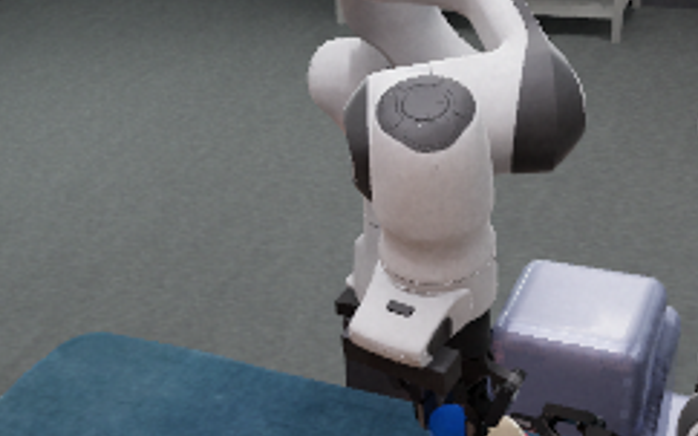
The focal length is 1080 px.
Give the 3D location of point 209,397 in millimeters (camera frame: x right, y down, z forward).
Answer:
(-189, 241, 1434)

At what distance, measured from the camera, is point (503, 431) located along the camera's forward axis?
1.199 m

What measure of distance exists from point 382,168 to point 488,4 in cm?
22.2

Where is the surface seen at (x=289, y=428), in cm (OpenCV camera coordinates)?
(-7.6, 27.0, 137.1)

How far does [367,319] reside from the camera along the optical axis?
81.4 cm

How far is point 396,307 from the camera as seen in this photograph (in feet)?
2.661

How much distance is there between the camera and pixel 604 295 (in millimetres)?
1557

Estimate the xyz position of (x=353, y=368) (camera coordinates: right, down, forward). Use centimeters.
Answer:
(0.6, 22.6, 162.1)

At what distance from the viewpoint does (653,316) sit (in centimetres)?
152.6

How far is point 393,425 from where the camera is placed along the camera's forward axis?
1370 mm

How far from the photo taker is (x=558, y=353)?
148.7 centimetres

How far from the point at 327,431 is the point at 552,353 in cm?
33.8

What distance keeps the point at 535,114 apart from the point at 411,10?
1.687 ft

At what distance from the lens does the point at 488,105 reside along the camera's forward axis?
2.715 feet

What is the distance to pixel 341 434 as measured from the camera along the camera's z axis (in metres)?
1.358
